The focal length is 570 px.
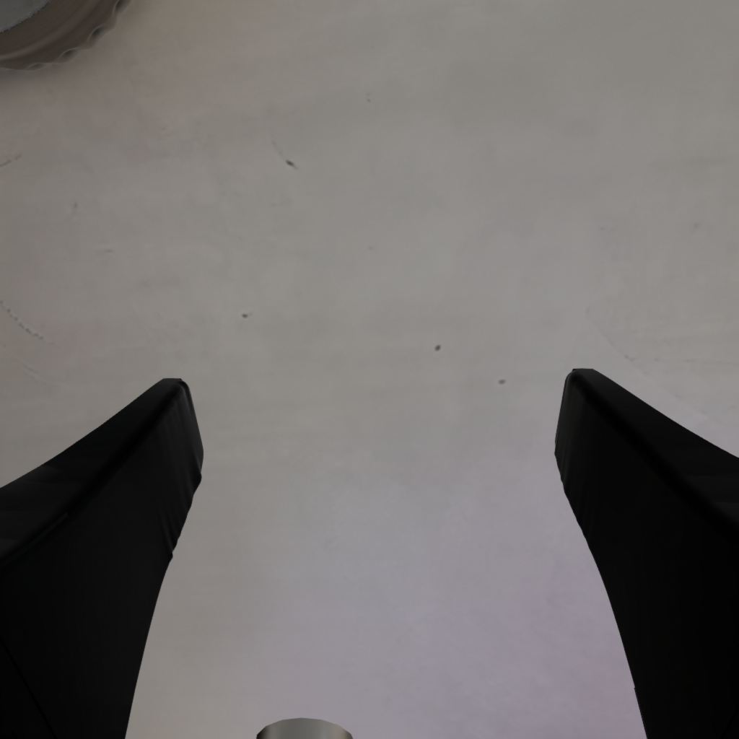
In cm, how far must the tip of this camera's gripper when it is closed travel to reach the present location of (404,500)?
16.9

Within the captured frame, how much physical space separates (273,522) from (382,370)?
0.096m

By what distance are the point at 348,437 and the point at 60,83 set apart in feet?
0.813

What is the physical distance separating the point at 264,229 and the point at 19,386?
161 mm

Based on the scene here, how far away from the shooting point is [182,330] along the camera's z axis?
11.82 inches

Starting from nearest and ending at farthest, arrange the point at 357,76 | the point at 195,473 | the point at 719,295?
1. the point at 195,473
2. the point at 719,295
3. the point at 357,76

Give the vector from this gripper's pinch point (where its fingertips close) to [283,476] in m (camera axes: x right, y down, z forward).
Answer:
(-0.045, 0.046, 0.167)

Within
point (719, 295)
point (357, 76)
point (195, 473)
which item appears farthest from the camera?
point (357, 76)

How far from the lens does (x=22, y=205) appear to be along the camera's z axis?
1.029 ft

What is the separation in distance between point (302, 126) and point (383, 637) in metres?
0.261

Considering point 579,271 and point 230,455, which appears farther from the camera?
point 230,455

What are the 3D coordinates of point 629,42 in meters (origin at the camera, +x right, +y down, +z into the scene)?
(0.123, -0.154, 0.270)

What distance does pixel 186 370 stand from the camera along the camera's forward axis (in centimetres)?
30.0

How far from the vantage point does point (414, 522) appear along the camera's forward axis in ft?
0.927

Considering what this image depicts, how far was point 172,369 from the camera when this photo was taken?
301 mm

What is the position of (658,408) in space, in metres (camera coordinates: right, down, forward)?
(0.135, 0.018, 0.267)

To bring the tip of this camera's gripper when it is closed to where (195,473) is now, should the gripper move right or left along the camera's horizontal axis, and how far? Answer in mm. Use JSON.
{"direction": "left", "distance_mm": 38}

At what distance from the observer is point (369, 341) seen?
28.6 cm

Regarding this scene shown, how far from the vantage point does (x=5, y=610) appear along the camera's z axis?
0.060 m

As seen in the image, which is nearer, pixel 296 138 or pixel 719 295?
pixel 719 295

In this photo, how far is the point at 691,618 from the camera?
72 millimetres

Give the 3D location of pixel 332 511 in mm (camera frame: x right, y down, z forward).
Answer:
(-19, 72, 288)

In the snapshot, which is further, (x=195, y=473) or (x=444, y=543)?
(x=444, y=543)

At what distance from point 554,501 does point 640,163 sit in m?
0.165

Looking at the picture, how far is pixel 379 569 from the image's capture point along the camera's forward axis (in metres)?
0.285

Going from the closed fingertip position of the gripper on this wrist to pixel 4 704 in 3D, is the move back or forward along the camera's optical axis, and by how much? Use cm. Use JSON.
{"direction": "back", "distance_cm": 6.4}

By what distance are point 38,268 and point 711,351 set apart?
34.5cm
